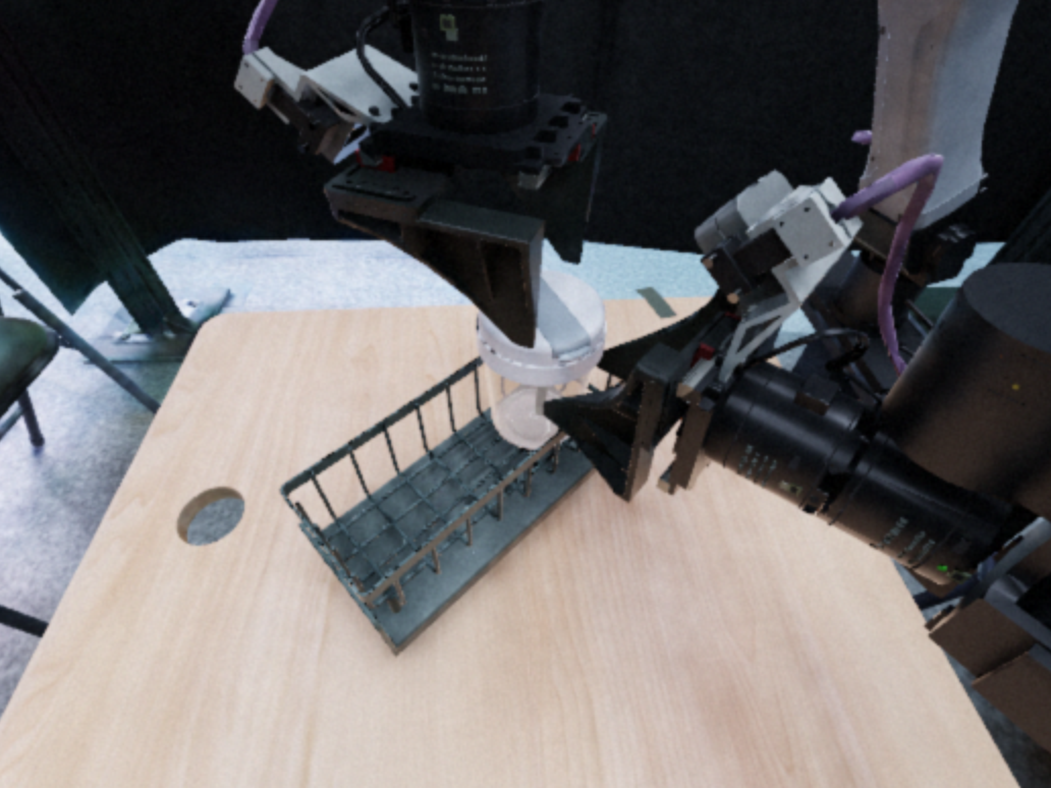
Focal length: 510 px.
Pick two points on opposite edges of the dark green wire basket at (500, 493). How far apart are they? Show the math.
Real span ~ 13.1 cm
Opposite edges: (386, 417), (496, 563)
Span in the image = sqrt((496 - 386)**2 + (563 - 417)**2) = 183 px
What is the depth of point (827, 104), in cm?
109.4
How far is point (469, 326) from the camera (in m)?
0.552
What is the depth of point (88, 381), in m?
1.329
